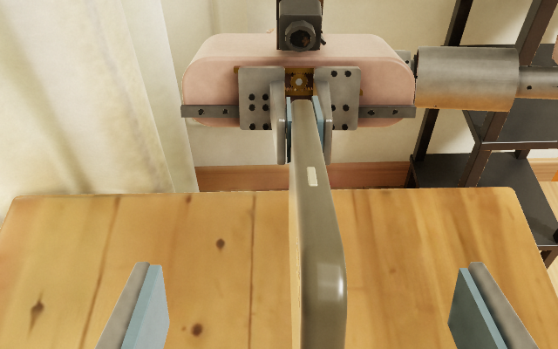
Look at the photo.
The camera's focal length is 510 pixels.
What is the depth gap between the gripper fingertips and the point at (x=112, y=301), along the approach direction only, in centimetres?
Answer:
Around 26 centimetres
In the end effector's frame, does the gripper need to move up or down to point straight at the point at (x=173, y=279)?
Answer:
Down
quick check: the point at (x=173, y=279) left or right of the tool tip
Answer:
Left
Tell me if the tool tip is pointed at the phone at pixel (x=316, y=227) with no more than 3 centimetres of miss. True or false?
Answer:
True
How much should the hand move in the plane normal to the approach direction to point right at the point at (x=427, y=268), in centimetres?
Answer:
Right 14 centimetres, then down 23 centimetres
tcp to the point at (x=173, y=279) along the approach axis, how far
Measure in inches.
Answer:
Around 11 inches
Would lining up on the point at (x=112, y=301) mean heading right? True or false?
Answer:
False
